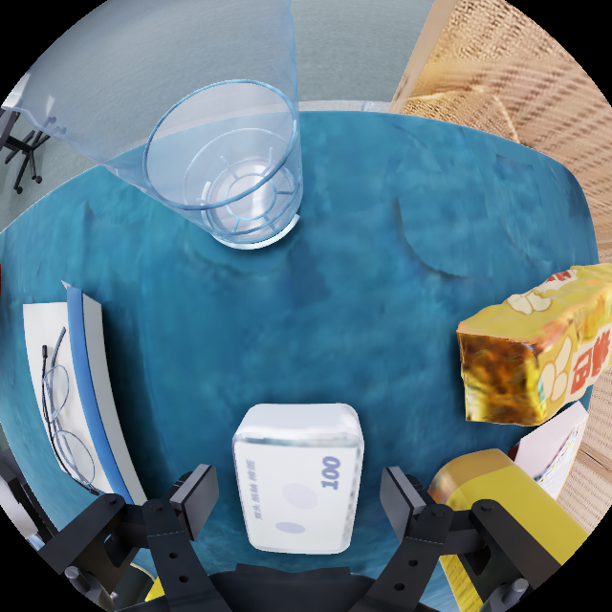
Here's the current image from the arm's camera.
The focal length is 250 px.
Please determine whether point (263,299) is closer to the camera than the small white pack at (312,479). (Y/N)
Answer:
N
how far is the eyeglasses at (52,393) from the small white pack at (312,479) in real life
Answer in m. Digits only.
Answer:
0.183
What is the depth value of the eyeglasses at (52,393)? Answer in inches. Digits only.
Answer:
4.1
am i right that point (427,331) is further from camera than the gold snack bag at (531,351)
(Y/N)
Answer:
Y
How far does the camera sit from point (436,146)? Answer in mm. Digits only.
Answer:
112
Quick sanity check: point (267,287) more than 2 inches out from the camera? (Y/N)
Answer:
Y
